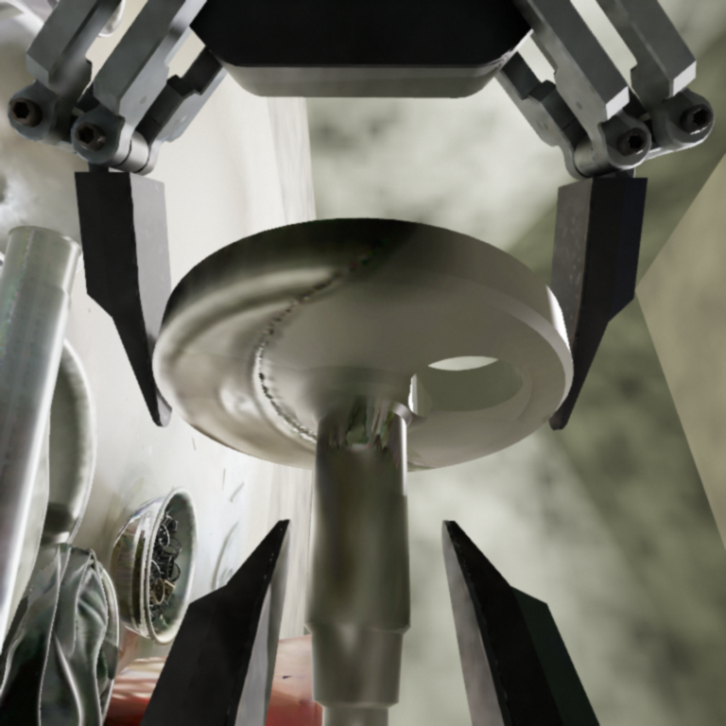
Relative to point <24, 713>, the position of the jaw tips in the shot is higher.
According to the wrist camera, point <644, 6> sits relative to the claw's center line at 10.8 cm up.
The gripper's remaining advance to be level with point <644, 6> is 1.0 cm.
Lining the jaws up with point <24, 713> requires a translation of 25.2 cm to the left and 29.6 cm down.
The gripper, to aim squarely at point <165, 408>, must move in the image up.
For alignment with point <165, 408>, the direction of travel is left.
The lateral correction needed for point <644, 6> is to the right.
